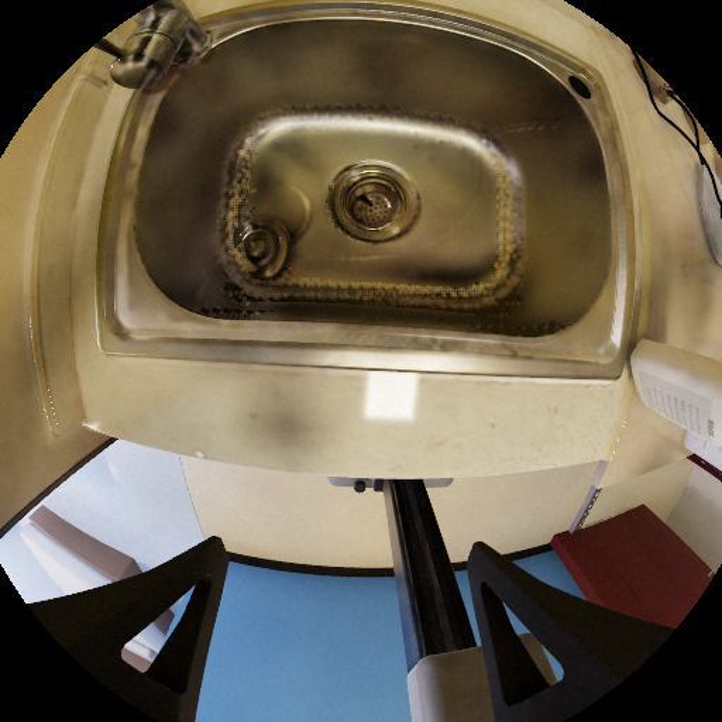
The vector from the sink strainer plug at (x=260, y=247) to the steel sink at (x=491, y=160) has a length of 34.5 cm.
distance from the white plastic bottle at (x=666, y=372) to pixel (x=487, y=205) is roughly 30.7 cm
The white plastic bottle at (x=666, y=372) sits 13.8 cm from the camera.
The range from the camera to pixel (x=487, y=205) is 32.9 cm.
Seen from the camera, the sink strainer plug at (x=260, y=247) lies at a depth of 32.2 cm.
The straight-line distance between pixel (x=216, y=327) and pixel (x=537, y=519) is 185.6 cm.
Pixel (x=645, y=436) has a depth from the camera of 20.9 cm.
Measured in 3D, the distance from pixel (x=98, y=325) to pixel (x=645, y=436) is 57.7 cm.
